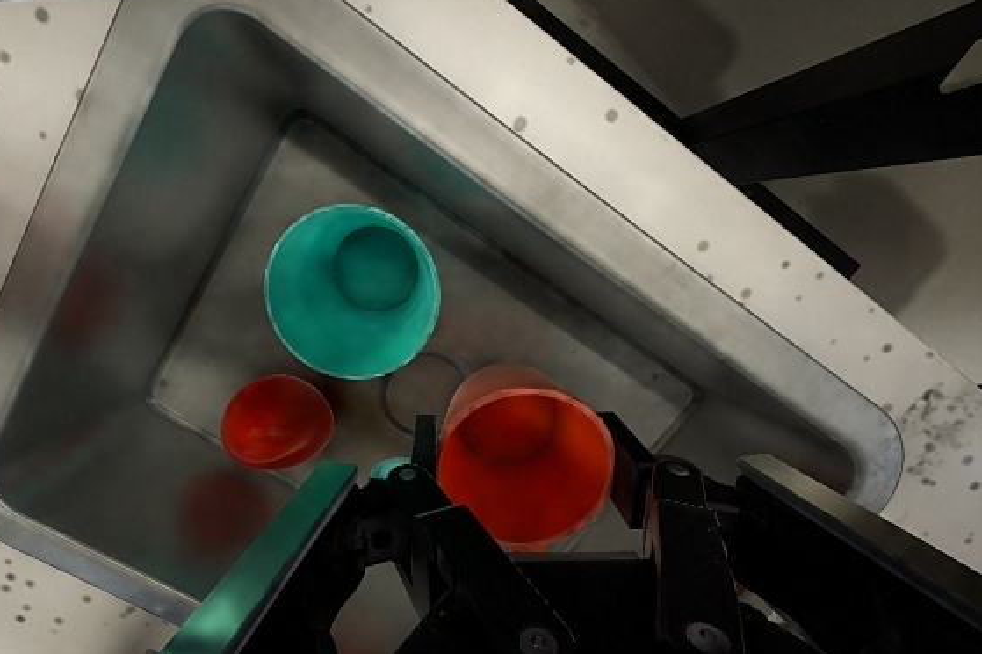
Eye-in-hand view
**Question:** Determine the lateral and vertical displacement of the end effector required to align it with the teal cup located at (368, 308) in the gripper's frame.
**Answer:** left 2.2 in / up 1.4 in

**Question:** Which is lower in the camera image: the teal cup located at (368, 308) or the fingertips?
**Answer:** the fingertips

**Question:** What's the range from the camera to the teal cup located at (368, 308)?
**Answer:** 7.6 in

